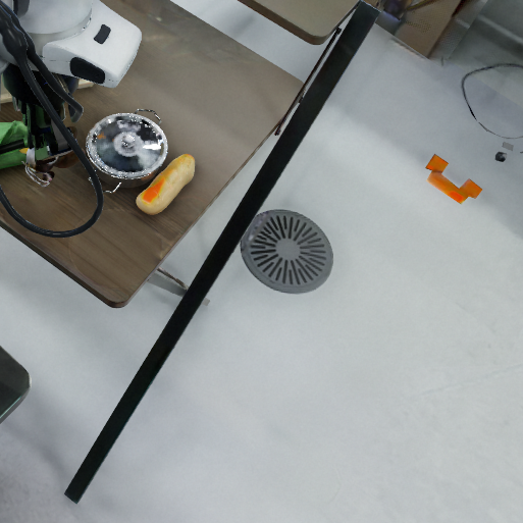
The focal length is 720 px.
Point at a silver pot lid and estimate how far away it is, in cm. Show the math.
Pixel: (110, 143)
Endpoints: (87, 145), (167, 145)
Size in the image = 167 − 87 = 80 px
Actual size ≈ 9.8 cm
Distance from the camera = focal length × actual size ÷ size in the image = 720 × 9.8 ÷ 80 = 88.2 cm
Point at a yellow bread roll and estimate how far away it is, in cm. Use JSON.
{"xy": [160, 187], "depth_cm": 86.3}
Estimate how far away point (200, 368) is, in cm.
150.8
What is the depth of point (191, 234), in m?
1.688
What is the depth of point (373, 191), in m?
1.866
